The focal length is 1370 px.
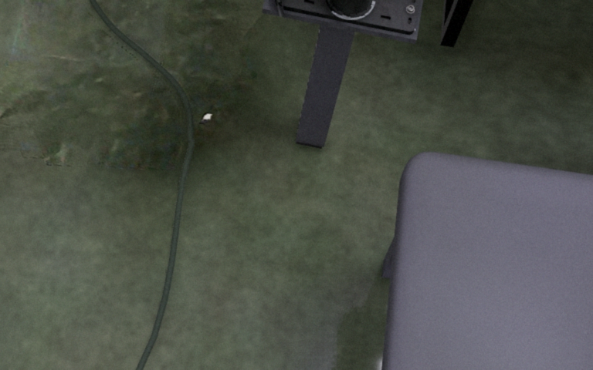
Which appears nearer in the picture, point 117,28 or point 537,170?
point 537,170

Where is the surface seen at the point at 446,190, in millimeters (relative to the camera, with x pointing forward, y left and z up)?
(1917, -210, -8)

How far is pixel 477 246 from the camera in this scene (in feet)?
6.184

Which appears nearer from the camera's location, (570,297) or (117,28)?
(570,297)

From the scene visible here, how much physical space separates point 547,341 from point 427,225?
0.743 feet

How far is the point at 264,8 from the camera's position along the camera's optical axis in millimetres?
1940

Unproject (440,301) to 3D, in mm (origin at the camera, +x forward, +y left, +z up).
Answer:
(1851, -195, -158)

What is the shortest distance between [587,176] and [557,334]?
25.0 centimetres

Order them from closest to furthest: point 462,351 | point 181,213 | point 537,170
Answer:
point 462,351, point 537,170, point 181,213

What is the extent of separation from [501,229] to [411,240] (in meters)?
0.126

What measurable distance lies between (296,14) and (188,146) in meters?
0.484

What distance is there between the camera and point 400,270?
1881 millimetres

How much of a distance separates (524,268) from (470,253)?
0.077 m

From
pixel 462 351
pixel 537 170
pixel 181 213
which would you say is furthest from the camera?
pixel 181 213

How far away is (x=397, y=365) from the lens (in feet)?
5.979

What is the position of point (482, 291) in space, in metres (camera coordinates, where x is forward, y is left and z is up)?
(1.859, -0.252, -0.145)

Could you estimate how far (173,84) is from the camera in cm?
239.6

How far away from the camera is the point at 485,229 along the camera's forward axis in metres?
1.896

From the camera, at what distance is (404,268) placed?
73.94 inches

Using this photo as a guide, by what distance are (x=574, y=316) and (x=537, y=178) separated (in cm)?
20.9

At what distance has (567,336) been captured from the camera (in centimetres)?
184.5

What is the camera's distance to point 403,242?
189.7 cm

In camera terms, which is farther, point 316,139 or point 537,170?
point 316,139
